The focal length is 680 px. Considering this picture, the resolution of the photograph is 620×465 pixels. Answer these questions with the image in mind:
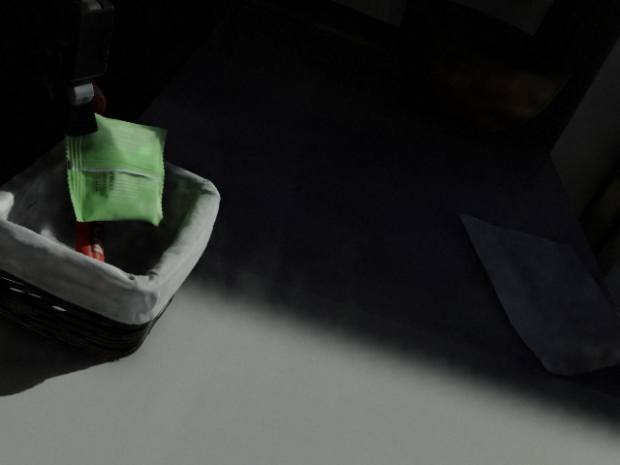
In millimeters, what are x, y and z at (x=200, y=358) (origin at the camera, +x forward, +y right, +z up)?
(564, -91, -104)

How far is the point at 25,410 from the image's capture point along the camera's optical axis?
1.551 feet

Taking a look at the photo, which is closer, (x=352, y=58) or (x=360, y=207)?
(x=360, y=207)

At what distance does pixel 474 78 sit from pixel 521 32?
289 millimetres

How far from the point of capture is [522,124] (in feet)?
4.417

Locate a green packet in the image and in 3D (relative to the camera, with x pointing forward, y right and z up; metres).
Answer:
(117, 170), at (0.540, -0.152, 0.049)

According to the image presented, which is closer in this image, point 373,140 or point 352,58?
point 373,140

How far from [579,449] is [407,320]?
7.81 inches

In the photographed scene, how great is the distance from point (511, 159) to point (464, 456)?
70.8 cm

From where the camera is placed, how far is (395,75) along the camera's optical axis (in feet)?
4.385

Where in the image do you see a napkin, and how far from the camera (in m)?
[563,336], 0.768 m

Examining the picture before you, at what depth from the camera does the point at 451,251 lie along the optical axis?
84.7 centimetres

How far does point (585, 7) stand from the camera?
4.422ft

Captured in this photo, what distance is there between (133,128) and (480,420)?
1.303 feet

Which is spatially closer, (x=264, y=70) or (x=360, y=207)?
(x=360, y=207)

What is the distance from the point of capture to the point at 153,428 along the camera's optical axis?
0.495 metres

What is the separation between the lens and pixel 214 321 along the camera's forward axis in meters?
0.607

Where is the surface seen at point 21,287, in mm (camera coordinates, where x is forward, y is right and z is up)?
(503, -212, -40)

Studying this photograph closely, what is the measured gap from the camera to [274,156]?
896 millimetres
